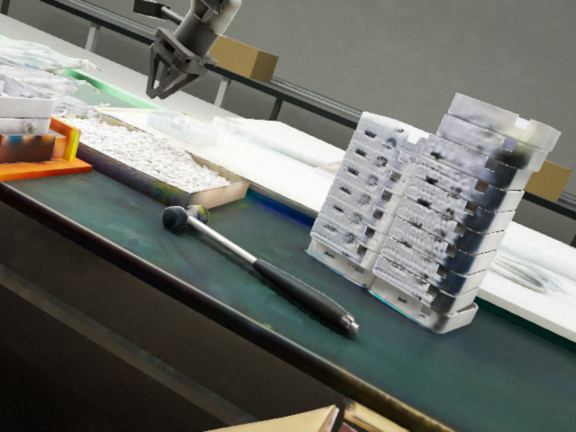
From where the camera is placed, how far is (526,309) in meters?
0.768

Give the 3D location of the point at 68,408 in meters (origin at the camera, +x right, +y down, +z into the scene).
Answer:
(-0.538, 0.471, 1.364)

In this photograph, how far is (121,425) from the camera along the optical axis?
4.507ft

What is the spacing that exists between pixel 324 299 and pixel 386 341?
0.081 m

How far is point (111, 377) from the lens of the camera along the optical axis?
1.524m

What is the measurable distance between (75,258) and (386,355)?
1.754m

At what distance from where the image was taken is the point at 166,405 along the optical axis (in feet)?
4.920

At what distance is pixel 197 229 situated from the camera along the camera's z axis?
65.9 centimetres

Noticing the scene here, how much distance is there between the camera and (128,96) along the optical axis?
1.324 meters

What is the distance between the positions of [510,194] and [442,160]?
0.082 metres

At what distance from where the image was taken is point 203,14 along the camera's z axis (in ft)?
2.704

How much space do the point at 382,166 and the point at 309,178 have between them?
0.412m

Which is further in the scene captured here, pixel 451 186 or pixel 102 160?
pixel 102 160

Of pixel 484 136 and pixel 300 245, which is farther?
pixel 300 245

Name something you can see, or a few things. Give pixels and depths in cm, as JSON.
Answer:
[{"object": "bagged white cord", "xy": [507, 266], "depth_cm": 88.5}, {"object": "orange fixture", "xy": [51, 157], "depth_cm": 70.9}]

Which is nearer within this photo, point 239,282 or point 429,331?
point 239,282

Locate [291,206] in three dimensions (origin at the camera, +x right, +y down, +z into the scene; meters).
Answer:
(0.005, -0.015, 0.871)

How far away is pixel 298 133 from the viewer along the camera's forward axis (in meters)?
1.440
